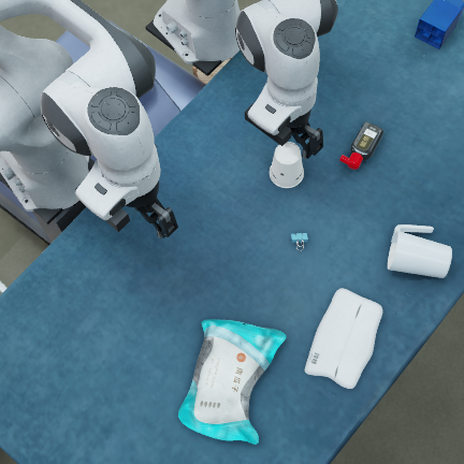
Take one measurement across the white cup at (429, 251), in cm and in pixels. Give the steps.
Physical span ≈ 12.6 cm
Opposite edges: (391, 245), (452, 255)
Apparent span = √((452 - 391)² + (255 - 245)²) = 62 px
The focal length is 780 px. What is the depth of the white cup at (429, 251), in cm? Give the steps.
Depth = focal length × physical span / apparent span = 780 × 12.6 / 62 = 158.5 cm
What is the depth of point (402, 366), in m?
1.501
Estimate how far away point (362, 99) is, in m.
1.743
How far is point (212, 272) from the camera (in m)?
1.606
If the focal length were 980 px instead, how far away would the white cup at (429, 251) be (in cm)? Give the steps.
Depth = focal length × physical span / apparent span = 980 × 12.6 / 62 = 199.2 cm
